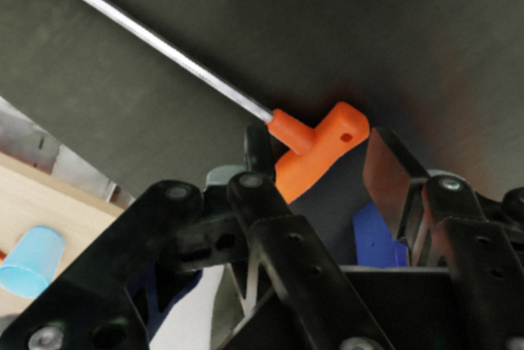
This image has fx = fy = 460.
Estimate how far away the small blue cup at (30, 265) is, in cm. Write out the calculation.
Real size ≈ 10.7 cm
Edges: (10, 291), (58, 232)
Apparent size = √((58 − 10)² + (291 − 232)²) = 76 px
Depth = focal length × real size ÷ apparent size = 460 × 10.7 ÷ 76 = 64.8 cm
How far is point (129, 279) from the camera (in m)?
0.088
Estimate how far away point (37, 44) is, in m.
0.212
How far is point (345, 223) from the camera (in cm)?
26.6
